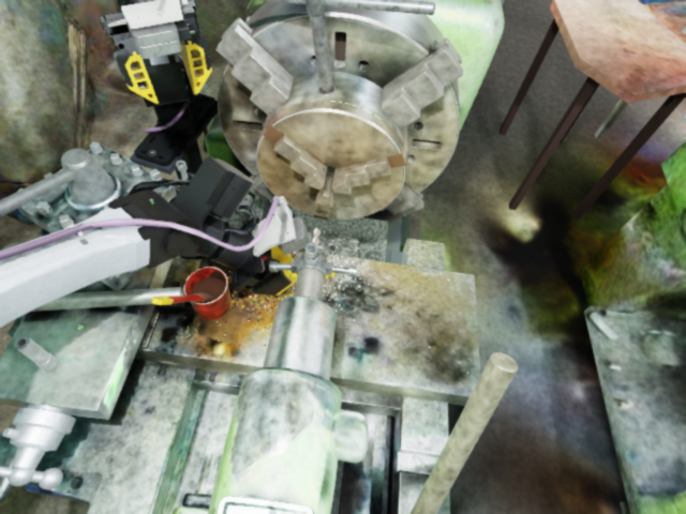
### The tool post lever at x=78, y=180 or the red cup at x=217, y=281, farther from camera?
red cup

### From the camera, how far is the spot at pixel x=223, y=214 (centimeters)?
57.2

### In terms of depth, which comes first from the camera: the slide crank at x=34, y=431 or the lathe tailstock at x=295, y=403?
lathe tailstock

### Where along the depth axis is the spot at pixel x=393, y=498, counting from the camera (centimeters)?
61.8

